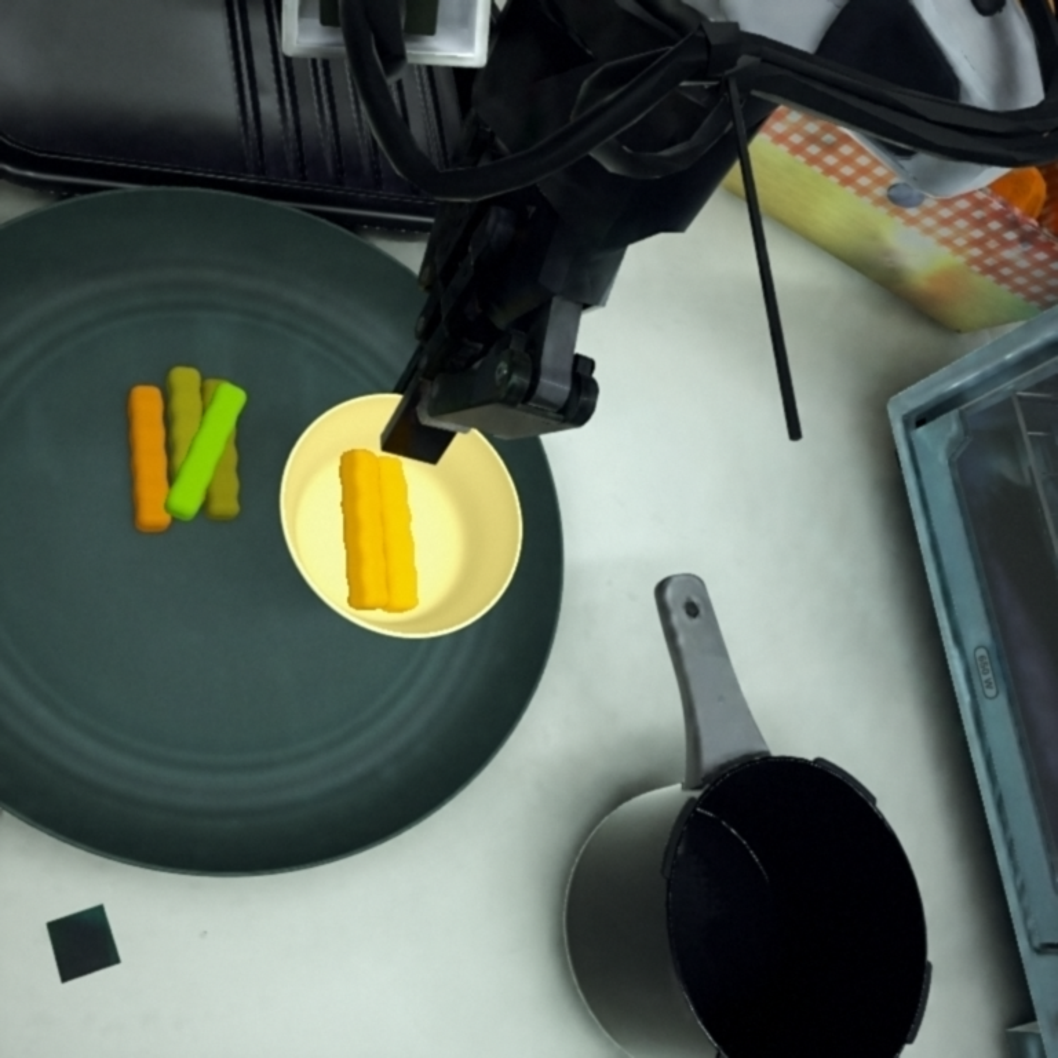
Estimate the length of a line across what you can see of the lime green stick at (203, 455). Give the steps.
Real size ≈ 5.3 cm
Endpoints: (176, 517), (234, 385)
Size in pixels = √((234 - 176)² + (517 - 385)²) = 144 px
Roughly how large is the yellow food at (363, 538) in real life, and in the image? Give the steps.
Real size ≈ 5.4 cm
Endpoints: (357, 449), (368, 610)
Size in pixels = √((368 - 357)² + (610 - 449)²) = 161 px
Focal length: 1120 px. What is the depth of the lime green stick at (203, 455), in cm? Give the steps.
Depth = focal length × real size / size in pixels = 1120 × 5.3 / 144 = 41.2 cm
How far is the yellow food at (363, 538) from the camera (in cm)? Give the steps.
Depth = focal length × real size / size in pixels = 1120 × 5.4 / 161 = 37.6 cm
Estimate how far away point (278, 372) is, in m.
0.442
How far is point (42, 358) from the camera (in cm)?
40.0
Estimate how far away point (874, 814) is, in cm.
42.0
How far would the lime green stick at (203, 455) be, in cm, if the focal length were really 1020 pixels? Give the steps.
Depth = focal length × real size / size in pixels = 1020 × 5.3 / 144 = 37.5 cm
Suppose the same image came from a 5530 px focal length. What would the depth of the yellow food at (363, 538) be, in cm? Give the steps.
Depth = focal length × real size / size in pixels = 5530 × 5.4 / 161 = 185.5 cm
